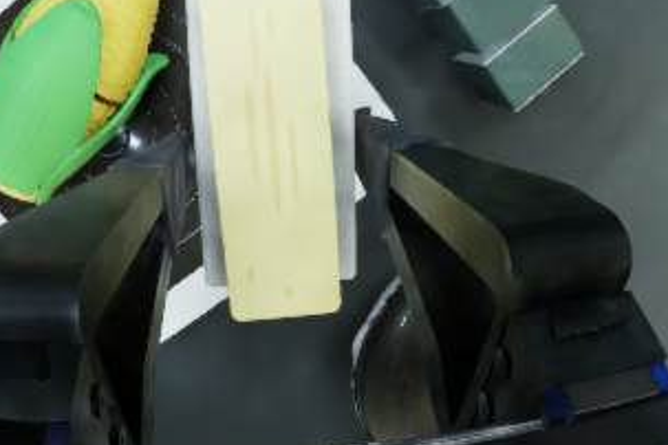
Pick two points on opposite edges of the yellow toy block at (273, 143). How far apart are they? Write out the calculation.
Actual span ≈ 2.5 cm
Opposite edges: (212, 149), (330, 139)
Apparent span = √((330 − 212)² + (149 − 139)²) = 118 px
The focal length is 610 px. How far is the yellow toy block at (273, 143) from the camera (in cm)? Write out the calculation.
Depth = focal length × actual span / apparent span = 610 × 2.5 / 118 = 12.9 cm
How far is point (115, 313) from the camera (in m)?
0.113
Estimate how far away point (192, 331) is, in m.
0.253
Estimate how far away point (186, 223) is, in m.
0.208
